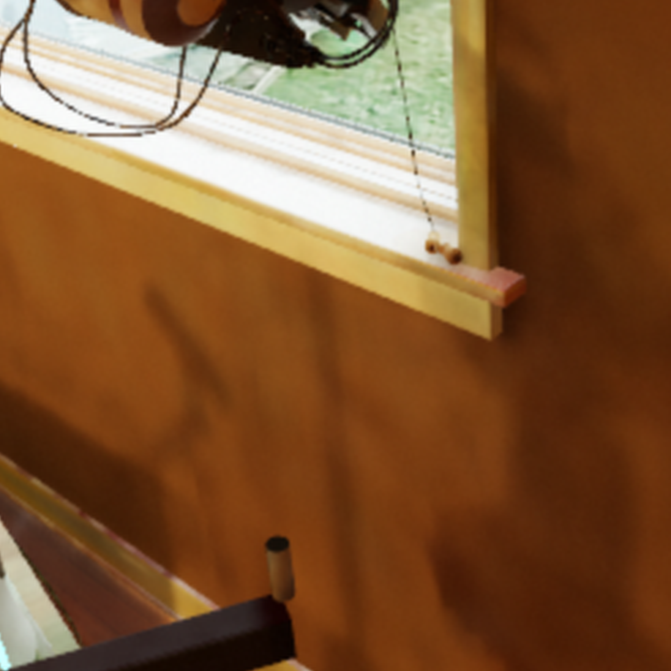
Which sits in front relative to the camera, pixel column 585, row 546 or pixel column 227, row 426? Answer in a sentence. Pixel column 585, row 546 sits closer.
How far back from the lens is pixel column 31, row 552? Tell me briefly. Estimated at 2.52 m.
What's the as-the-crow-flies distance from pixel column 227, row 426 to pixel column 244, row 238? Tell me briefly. Somewhere around 0.40 m.
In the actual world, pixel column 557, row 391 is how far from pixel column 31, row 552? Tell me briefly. Straight line: 1.46 m.
